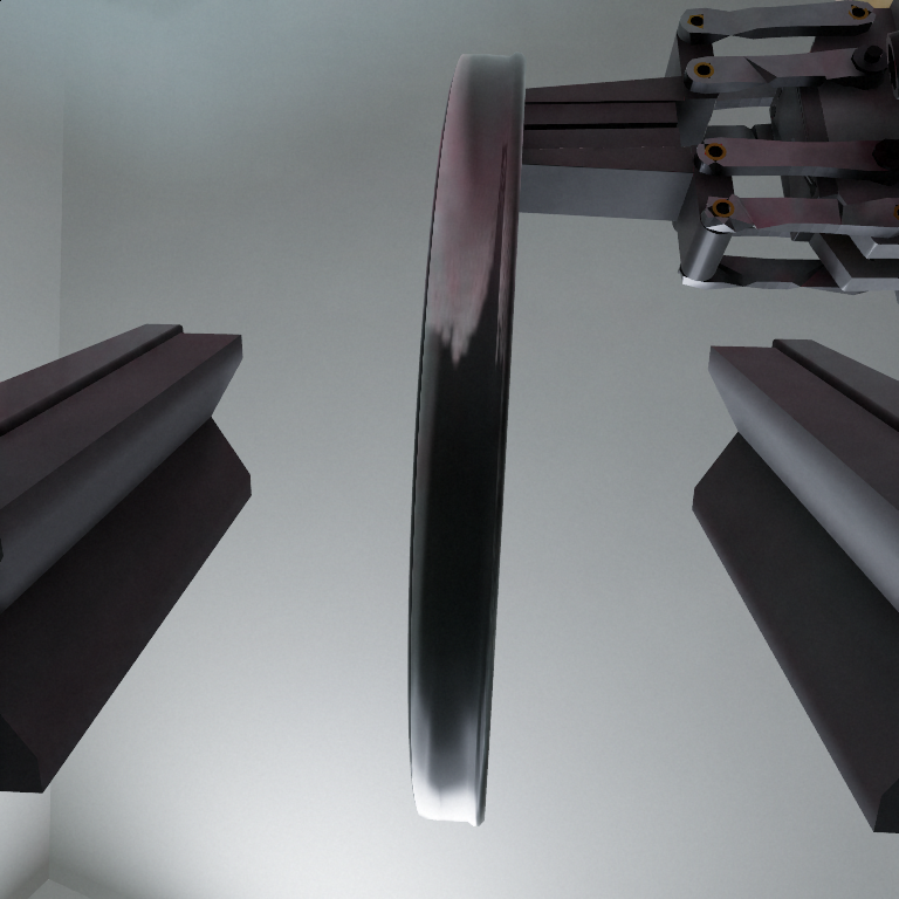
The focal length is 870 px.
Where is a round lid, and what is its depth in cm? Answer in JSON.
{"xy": [457, 370], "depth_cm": 14.1}
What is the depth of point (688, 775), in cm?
135.6
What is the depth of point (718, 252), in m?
0.248
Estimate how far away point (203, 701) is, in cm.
164.6
